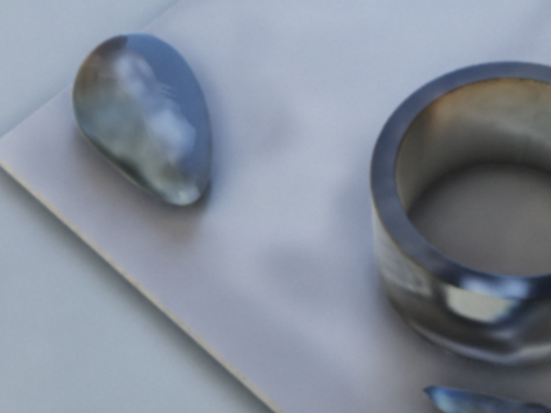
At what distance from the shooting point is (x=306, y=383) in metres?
0.331

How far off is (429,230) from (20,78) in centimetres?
18.3

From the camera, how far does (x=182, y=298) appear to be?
0.353m

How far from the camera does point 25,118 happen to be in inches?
16.31

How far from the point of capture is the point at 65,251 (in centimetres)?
37.9

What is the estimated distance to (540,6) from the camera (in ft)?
1.329

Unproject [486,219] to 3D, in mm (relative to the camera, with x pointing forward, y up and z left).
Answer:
(356, -5, -74)

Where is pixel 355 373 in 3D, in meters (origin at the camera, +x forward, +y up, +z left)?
(0.330, -0.055, -0.026)

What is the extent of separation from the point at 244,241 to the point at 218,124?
5.4 centimetres

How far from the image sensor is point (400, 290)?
0.321 m

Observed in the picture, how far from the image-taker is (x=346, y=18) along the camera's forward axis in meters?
0.413

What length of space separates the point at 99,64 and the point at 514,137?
0.151 m

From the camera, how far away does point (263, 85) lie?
399 millimetres

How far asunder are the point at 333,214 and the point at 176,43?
0.104 metres

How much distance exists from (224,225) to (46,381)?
3.22 inches

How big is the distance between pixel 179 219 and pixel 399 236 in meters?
0.099

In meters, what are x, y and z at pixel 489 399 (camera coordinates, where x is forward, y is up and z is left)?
(0.306, -0.059, -0.065)

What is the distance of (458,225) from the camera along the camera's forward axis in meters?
0.356
